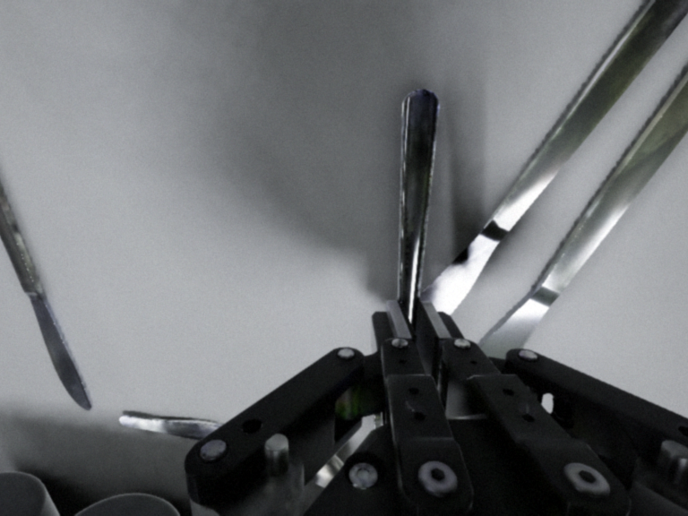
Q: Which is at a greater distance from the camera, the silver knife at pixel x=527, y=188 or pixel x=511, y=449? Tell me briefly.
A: The silver knife at pixel x=527, y=188 is farther.
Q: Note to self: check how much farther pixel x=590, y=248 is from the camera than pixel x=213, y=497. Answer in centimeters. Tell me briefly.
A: Estimated 8.1 centimeters.
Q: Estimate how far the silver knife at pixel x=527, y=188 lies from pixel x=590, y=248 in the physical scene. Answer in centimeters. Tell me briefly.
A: Somewhere around 3.8 centimeters.
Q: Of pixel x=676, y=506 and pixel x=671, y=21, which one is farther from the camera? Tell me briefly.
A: Farther: pixel x=671, y=21
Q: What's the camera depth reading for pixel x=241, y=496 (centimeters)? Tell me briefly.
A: Depth: 7.5 centimeters.
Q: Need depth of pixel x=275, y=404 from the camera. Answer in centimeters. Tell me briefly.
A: Somewhere near 9.1 centimeters.
